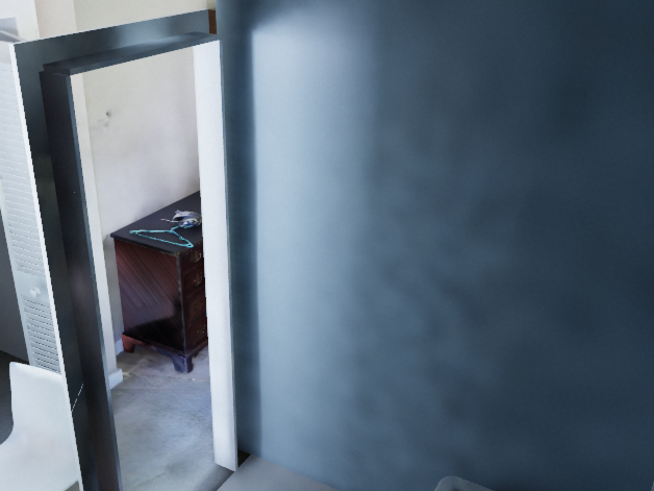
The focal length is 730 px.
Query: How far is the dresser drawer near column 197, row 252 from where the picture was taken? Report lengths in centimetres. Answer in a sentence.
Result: It's roughly 408 cm from the lens.
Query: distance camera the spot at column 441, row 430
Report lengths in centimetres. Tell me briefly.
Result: 300 cm or so.
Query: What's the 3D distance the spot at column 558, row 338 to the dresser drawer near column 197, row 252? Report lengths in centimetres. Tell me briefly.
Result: ~217 cm
